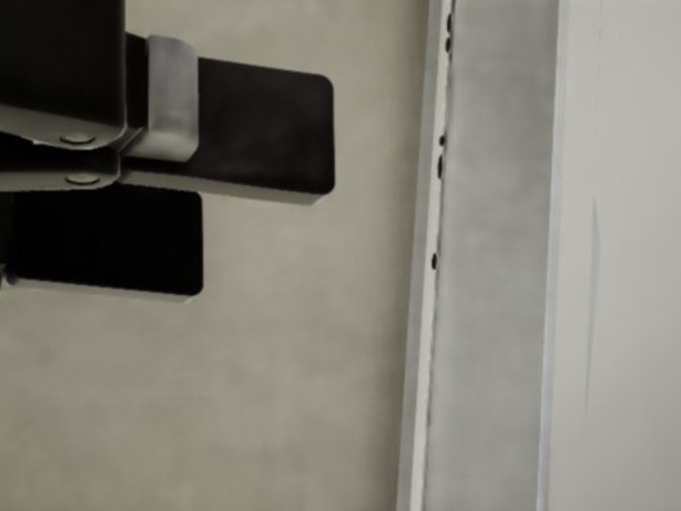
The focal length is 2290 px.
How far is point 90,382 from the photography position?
0.526 meters

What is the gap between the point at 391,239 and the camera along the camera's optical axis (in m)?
0.538

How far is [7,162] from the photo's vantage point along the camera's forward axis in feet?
1.180

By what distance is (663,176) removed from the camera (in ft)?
0.704

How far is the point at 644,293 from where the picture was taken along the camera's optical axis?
0.211 m

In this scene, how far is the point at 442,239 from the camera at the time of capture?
0.480m

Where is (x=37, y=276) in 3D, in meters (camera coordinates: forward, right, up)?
(0.428, -0.057, -0.004)

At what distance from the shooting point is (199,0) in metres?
0.554

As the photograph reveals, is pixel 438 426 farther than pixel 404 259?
No

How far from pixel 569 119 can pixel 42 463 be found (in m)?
0.323

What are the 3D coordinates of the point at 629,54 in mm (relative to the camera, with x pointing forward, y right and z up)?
(218, 28, 19)

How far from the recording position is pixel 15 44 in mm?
335

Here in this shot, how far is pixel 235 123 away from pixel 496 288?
0.373 ft

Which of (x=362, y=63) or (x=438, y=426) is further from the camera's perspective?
(x=362, y=63)

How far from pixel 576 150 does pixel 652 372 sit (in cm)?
2.2

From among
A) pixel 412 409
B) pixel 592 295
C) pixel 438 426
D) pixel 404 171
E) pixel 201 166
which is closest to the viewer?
pixel 592 295

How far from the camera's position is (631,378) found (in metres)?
0.209

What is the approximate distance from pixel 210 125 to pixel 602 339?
0.175 m

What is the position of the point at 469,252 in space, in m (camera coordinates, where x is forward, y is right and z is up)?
(0.479, 0.027, 0.001)

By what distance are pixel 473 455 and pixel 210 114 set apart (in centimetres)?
12.0

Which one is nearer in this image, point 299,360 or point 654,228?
point 654,228

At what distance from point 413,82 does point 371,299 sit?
0.055m

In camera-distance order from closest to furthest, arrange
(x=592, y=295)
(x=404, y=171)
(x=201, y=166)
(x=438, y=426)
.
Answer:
(x=592, y=295) → (x=201, y=166) → (x=438, y=426) → (x=404, y=171)
